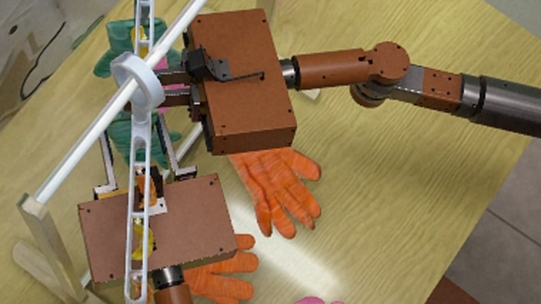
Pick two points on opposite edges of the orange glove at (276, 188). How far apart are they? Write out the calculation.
True size ≈ 10.8 cm
Edges: (251, 200), (320, 169)
Size in the image = sqrt((320 - 251)^2 + (200 - 169)^2) = 76 px
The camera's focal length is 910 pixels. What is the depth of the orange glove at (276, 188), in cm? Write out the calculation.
Distance from the camera = focal length * true size / size in the image = 910 * 10.8 / 76 = 129.3 cm
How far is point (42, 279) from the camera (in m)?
1.20
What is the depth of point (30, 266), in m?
1.20
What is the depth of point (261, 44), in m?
1.00
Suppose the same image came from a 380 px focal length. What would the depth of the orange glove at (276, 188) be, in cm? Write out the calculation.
Distance from the camera = focal length * true size / size in the image = 380 * 10.8 / 76 = 54.0 cm
